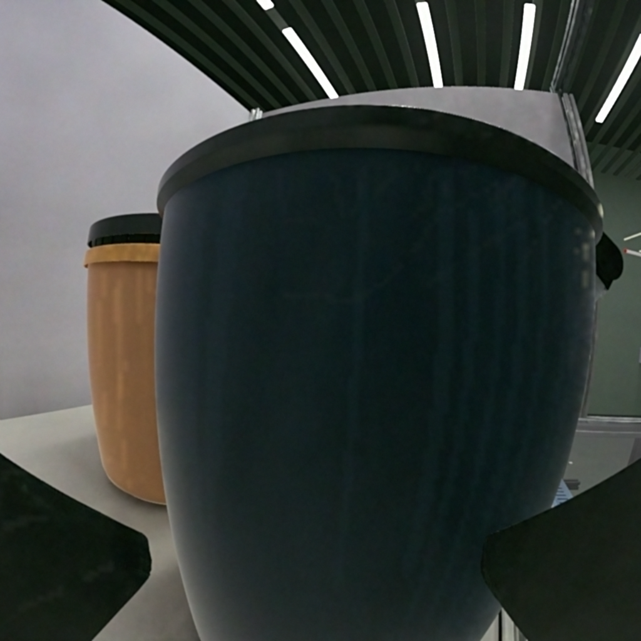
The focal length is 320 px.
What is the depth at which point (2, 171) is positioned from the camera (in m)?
0.330

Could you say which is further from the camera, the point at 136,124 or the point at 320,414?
the point at 136,124

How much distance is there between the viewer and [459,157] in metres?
0.064

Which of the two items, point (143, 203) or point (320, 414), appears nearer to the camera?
point (320, 414)

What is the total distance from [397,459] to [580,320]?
7.1 centimetres

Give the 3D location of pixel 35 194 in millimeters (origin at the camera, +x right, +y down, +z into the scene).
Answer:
(-537, -238, 410)

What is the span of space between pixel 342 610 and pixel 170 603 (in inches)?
7.36

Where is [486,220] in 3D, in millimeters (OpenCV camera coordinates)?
(38, -23, 65)

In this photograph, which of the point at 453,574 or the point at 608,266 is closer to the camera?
the point at 453,574

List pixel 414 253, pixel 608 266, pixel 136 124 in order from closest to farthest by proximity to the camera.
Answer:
pixel 414 253
pixel 608 266
pixel 136 124

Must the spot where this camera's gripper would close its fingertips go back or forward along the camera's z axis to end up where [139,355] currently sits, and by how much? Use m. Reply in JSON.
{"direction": "forward", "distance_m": 0.196}

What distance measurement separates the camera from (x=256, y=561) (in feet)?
0.257

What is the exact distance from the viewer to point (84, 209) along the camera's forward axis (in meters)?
0.521

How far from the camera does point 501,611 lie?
0.495ft

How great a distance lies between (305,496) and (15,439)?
0.531 meters

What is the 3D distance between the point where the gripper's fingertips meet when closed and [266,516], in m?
0.019

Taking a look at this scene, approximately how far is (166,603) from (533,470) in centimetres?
25.4

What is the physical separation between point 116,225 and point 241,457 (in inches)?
10.50

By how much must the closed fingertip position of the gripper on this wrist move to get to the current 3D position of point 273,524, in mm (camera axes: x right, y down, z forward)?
(-10, 3, 13)

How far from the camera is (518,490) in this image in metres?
0.072

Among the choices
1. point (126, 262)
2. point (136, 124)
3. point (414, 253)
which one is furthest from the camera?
point (136, 124)

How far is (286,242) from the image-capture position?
0.072 meters

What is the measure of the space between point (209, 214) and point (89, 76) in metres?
0.769

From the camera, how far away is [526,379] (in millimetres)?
69

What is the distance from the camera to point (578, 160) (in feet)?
1.990

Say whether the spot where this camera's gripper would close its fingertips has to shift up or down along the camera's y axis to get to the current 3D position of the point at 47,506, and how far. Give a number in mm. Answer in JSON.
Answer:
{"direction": "up", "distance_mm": 20}

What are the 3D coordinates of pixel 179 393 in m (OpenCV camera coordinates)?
(-0.044, 0.023, 0.093)
